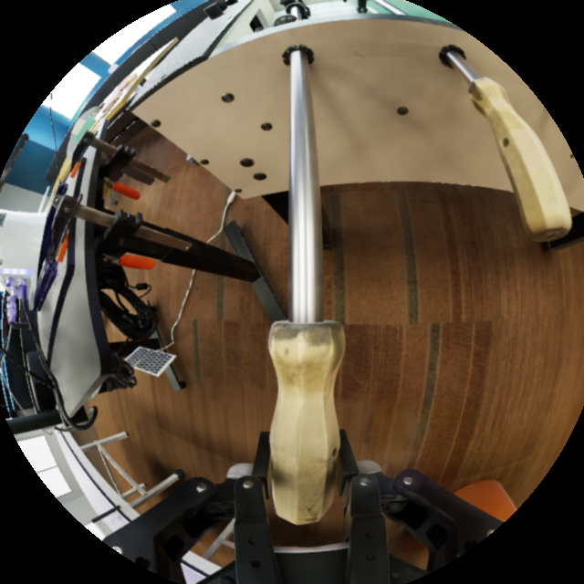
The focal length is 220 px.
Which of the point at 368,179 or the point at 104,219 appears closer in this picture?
the point at 104,219

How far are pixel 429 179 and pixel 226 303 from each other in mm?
981

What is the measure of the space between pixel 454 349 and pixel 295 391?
3.140 ft

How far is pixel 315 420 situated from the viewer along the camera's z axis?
0.265 feet

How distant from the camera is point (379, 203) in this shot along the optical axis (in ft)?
2.81

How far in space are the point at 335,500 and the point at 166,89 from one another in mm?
1571

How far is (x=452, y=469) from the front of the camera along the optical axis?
620 millimetres

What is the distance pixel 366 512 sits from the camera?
0.148ft

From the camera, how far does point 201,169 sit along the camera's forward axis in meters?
1.20

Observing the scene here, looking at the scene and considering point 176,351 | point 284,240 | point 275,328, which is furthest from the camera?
point 176,351

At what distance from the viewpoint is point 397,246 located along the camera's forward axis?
0.82 m

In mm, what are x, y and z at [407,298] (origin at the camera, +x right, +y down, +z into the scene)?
(473, 28, 798)

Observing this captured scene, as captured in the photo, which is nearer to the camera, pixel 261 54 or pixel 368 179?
pixel 261 54

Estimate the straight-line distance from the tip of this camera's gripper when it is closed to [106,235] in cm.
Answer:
33.7

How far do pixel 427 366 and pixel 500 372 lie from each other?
1.394ft

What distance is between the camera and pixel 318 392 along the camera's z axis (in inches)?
3.26

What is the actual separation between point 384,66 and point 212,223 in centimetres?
115.8

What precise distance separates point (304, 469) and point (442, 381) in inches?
37.71

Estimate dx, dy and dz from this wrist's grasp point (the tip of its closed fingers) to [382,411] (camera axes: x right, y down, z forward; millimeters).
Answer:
(390, 428, 678)

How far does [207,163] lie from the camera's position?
279mm

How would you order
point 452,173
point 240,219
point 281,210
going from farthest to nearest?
1. point 240,219
2. point 281,210
3. point 452,173

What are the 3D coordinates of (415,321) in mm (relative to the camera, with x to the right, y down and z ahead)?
(507, 122, 780)

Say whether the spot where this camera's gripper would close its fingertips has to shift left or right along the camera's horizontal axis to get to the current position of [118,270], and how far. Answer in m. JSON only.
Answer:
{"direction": "left", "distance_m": 0.324}

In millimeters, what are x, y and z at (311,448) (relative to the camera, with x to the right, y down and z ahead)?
(9, 68, 77)

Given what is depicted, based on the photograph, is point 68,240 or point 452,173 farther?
point 452,173

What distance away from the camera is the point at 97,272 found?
0.24m

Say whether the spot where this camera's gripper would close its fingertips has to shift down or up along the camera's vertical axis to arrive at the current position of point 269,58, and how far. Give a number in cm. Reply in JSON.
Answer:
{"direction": "up", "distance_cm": 30.5}
